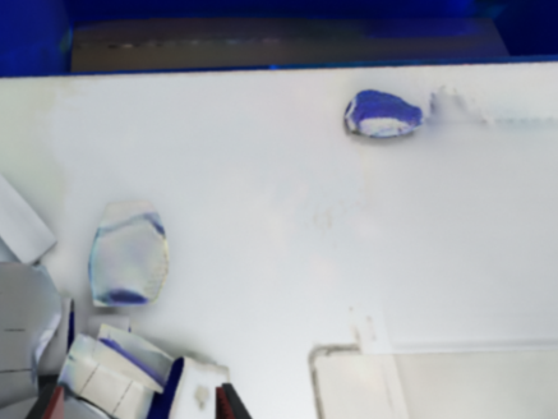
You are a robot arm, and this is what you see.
Operator: I'd like the distance from the camera to point <121, 185>. (Unit: cm)
Robot: The depth is 32.3 cm.
Operator: Which is the more faraway one, point <119, 406> or point <277, 381>?
Robot: That's point <277, 381>.
Operator: Could you tell me how far apart point <134, 254> and point <119, 406> really are? (Unit: cm)
Robot: Roughly 10.1 cm.
Operator: Which of these two is further from the camera: point <461, 373>, point <175, 331>?
Robot: That would be point <461, 373>.
Operator: At what distance from the camera does point <134, 254> appear? (Unit: cm)
Robot: Roughly 27.2 cm.
Operator: Tell me how far it is between point <264, 394> and point <277, 381>. (Unit: cm)
Robot: roughly 1.3 cm
Operator: Please report the distance between the lens and point <264, 394>. (Unit: cm)
Robot: Depth: 29.0 cm.
Operator: Distance of point <175, 331> relative to point <121, 185>? (Unit: cm)
Robot: About 13.0 cm, straight-line.
